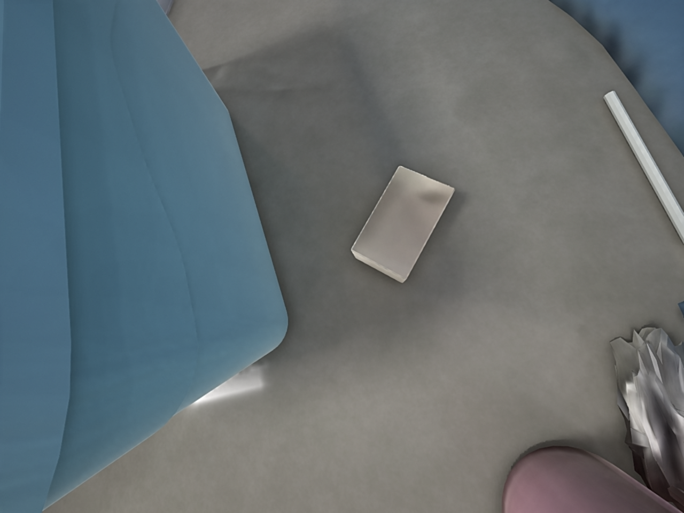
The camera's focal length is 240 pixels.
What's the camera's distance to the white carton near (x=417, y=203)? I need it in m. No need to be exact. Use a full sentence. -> From the look of it, the white carton near (x=417, y=203) is 0.16 m from the camera.
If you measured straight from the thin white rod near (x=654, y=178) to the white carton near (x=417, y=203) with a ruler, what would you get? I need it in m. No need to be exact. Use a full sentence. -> The thin white rod near (x=654, y=178) and the white carton near (x=417, y=203) sit about 0.16 m from each other.
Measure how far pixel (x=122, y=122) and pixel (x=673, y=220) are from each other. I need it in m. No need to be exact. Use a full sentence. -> The estimated distance from pixel (x=673, y=220) to pixel (x=122, y=122) is 0.31 m.
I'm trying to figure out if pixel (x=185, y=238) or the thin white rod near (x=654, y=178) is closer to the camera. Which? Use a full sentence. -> Between pixel (x=185, y=238) and the thin white rod near (x=654, y=178), the one more in the foreground is pixel (x=185, y=238).
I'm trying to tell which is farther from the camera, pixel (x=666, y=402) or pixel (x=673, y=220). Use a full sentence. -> As for pixel (x=666, y=402) and pixel (x=673, y=220), the farther away is pixel (x=673, y=220).
